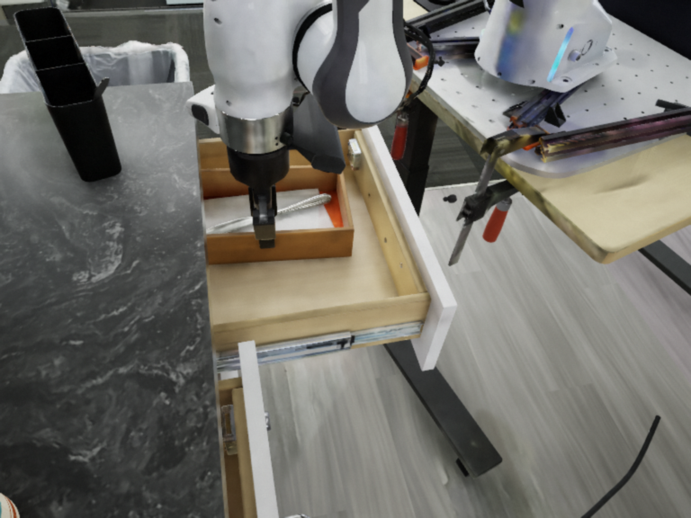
Looking through the camera, the black utensil holder located at 74,107 is about 58.8 cm away.
The orange napkin located at 334,209 sits 86.0 cm from the camera.
The estimated depth of the spot at pixel 637,178 from the camera is 70.4 cm.
The distance between the lens and the spot at pixel 490,422 is 140.3 cm.
Looking through the camera, the spot at pixel 561,346 is about 157.3 cm away.
